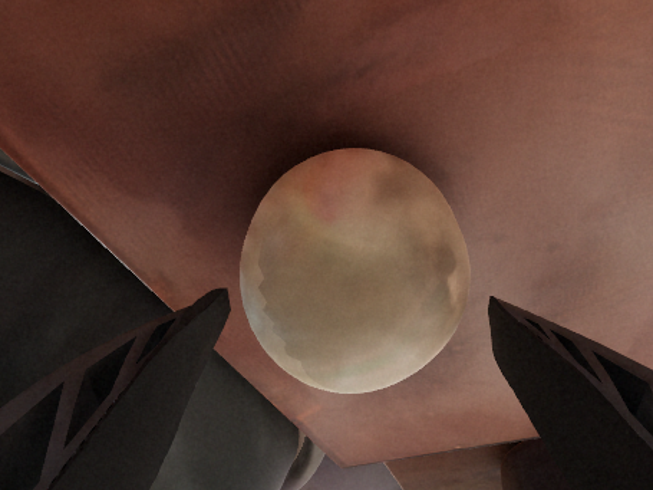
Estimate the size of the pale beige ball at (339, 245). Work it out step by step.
Actual span ≈ 6.6 cm
Edge pixels: (298, 163), (405, 377)
Apparent span = √((405 - 298)² + (377 - 163)²) = 239 px
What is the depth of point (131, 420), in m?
0.061
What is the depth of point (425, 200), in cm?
9.2
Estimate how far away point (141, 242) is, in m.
0.140
